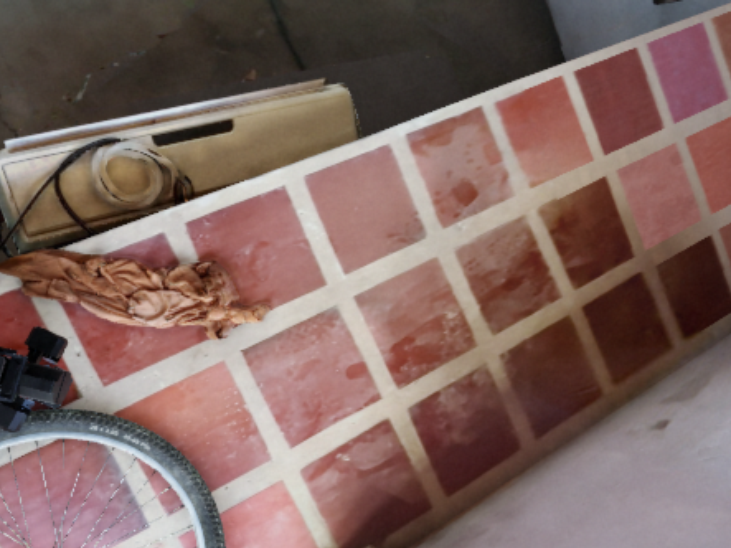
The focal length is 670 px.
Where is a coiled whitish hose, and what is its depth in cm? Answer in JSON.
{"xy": [103, 160], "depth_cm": 159.2}
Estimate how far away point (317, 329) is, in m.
1.541
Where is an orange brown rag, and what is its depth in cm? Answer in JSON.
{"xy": [99, 274], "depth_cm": 135.1}
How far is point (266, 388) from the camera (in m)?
1.491
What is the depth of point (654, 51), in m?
1.958
